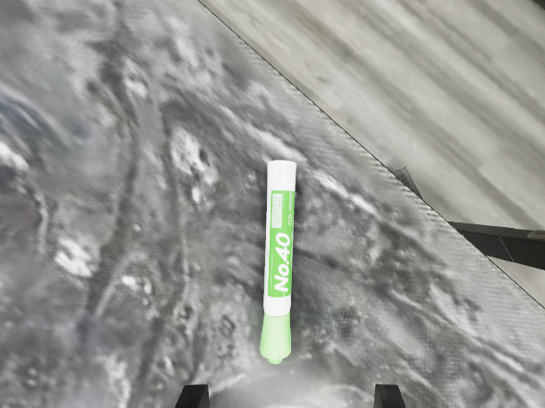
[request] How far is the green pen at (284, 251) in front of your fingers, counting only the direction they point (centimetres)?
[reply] 6.5 centimetres.
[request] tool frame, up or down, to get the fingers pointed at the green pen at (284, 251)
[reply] Up.
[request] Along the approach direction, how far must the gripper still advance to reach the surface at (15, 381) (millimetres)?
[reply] 56 millimetres.
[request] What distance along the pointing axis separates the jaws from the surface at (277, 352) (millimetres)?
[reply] 47 millimetres.
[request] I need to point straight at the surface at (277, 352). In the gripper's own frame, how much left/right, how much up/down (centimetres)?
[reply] 0.8 centimetres to the left, 3.3 centimetres down.
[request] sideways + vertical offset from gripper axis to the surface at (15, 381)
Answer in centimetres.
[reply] 17.7 centimetres to the left, 6.6 centimetres down.
